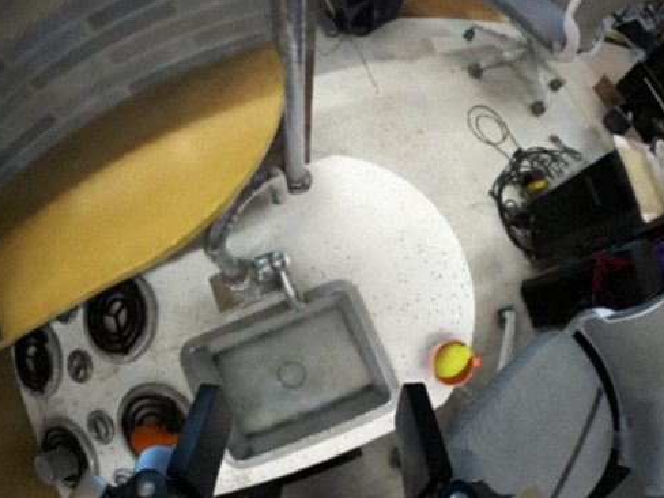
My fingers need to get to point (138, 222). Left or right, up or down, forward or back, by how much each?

10.1 cm to the left, 4.2 cm up and 7.5 cm forward in the gripper frame.

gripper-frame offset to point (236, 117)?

Go 5.0 cm to the left, 9.2 cm up and 12.1 cm forward.

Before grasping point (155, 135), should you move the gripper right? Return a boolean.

False

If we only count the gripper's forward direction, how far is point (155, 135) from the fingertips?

11.4 cm from the fingertips.

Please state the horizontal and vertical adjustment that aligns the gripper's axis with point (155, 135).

In the gripper's frame, pointing the fingers straight at point (155, 135) calls for a shift of 10.3 cm to the left and 8.8 cm up.

